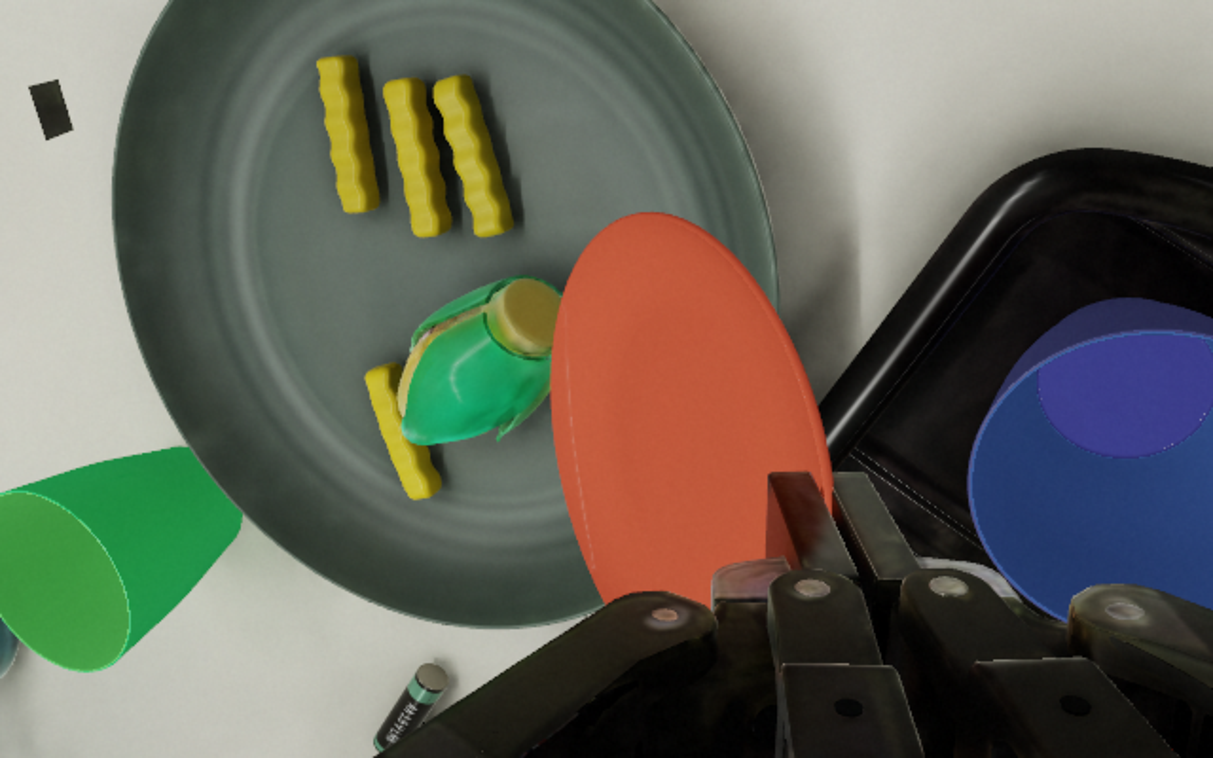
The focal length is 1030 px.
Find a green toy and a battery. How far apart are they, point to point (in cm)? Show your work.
Green toy: pixel (452, 385), depth ≈ 32.5 cm
Battery: pixel (402, 711), depth ≈ 43.7 cm
Gap in the image plane ≈ 14.4 cm
Depth gap = 43.7 − 32.5 = 11.2 cm
Distance = √(gap in the image plane² + depth gap²) = √(14.4² + 11.2²) = 18.2 cm
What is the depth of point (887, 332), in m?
0.294
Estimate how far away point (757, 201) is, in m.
0.291
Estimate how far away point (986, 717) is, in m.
0.101
